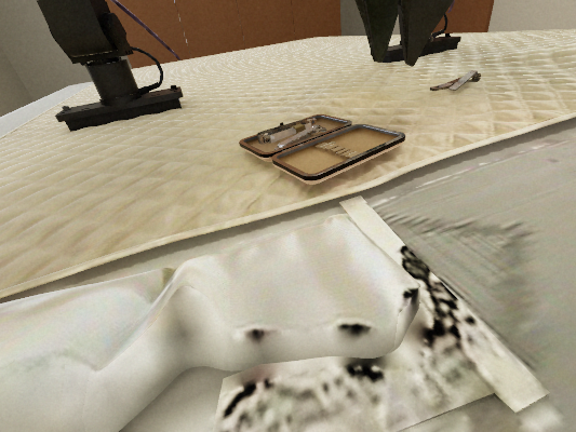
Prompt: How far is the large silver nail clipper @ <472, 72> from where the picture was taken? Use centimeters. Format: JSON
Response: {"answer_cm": 37.7}

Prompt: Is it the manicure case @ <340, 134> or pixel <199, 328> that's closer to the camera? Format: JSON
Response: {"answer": "pixel <199, 328>"}

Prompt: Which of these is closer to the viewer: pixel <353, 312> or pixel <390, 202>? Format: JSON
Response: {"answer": "pixel <353, 312>"}

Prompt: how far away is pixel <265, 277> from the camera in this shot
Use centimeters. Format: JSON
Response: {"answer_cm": 15.0}

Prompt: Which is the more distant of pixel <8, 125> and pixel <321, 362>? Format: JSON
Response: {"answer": "pixel <8, 125>"}

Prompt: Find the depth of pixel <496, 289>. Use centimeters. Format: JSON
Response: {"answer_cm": 12.6}

